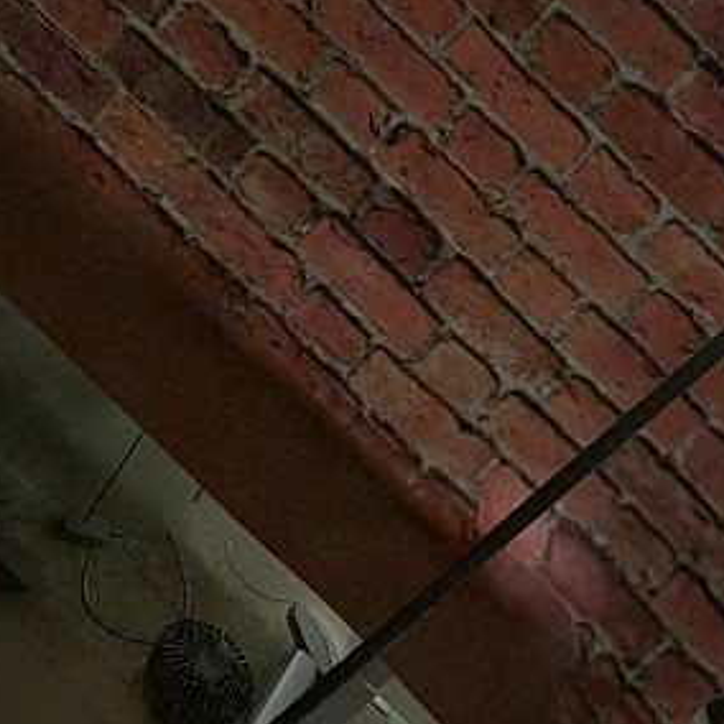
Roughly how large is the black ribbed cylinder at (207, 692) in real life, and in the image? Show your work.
True size ≈ 19.8 cm
Opposite edges: (155, 639), (236, 721)
Size in pixels = √((236 - 155)² + (721 - 639)²) = 115 px
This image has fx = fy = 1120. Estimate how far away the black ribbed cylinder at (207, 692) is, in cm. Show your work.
Depth = focal length × true size / size in pixels = 1120 × 19.8 / 115 = 192.8 cm
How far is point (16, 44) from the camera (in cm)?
126.7
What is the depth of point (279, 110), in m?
1.25
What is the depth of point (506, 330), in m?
1.29
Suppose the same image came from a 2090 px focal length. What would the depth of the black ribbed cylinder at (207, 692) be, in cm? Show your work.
Depth = focal length × true size / size in pixels = 2090 × 19.8 / 115 = 359.8 cm
